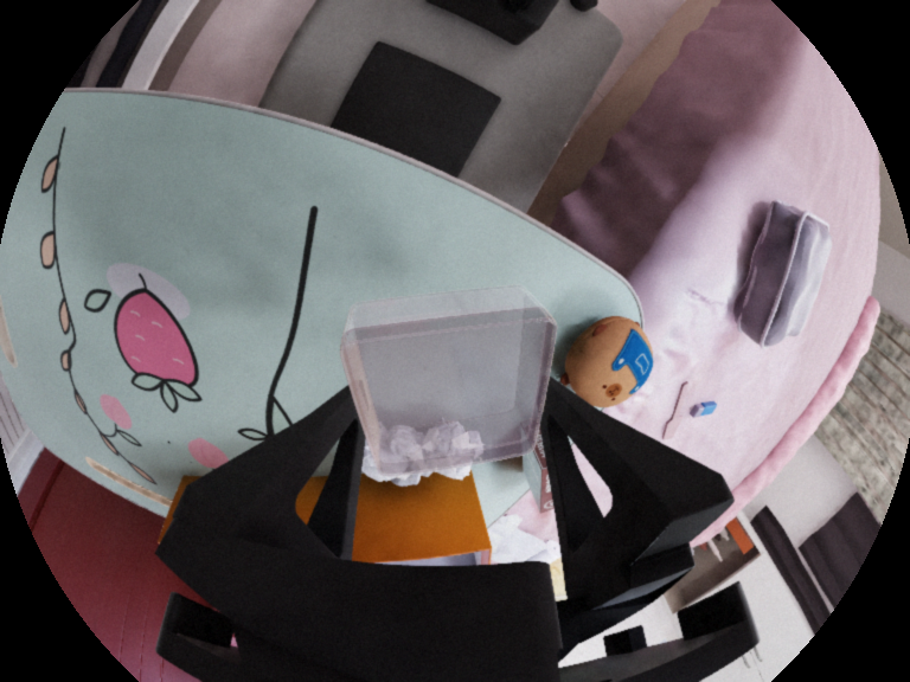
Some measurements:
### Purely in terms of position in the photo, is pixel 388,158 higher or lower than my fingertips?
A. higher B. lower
A.

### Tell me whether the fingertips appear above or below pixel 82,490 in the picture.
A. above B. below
A.

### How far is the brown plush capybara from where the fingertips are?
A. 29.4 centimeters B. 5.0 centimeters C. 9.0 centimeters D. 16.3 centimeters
C.

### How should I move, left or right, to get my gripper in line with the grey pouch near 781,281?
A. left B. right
B.

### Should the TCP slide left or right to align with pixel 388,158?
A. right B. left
B.

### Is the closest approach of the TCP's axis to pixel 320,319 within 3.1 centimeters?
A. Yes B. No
B.

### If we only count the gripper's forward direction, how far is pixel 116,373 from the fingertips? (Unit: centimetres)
1.1 centimeters

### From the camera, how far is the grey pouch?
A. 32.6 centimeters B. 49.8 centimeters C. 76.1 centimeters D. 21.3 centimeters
D.

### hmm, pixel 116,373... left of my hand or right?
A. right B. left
B.

